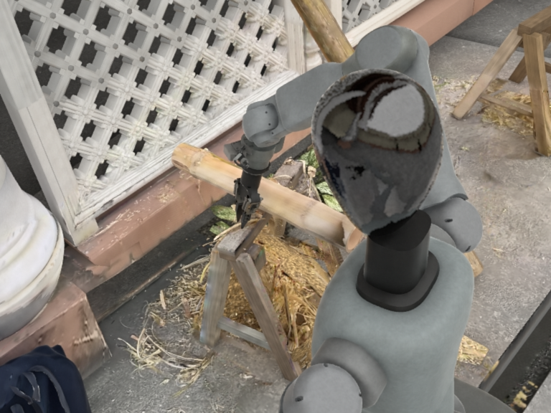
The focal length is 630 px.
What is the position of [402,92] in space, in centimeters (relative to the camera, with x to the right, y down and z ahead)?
(15.1, -13.6, 74.3)

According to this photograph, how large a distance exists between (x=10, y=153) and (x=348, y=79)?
7.793ft

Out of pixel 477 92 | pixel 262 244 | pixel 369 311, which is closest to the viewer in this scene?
pixel 369 311

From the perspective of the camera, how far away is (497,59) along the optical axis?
241.6cm

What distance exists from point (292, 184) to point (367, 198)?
94.8 centimetres

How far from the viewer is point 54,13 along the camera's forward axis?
1502 mm

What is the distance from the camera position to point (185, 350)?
1903 millimetres

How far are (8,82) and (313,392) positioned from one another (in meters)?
1.06

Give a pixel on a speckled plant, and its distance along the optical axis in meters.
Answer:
(227, 211), 2.187 meters

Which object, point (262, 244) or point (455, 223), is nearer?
point (455, 223)

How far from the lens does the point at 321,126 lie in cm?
79.0

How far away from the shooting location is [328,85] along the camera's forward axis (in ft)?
4.15

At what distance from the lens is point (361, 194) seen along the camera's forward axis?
2.650 ft

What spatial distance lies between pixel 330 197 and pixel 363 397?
56.38 inches

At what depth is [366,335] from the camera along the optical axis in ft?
2.98

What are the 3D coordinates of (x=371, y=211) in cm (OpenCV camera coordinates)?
(12.7, 0.7, 82.3)

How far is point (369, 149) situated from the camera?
2.478 ft

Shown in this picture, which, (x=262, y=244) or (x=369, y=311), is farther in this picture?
(x=262, y=244)

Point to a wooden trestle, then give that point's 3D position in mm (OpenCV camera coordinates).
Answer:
(530, 36), at (922, -613, 2264)
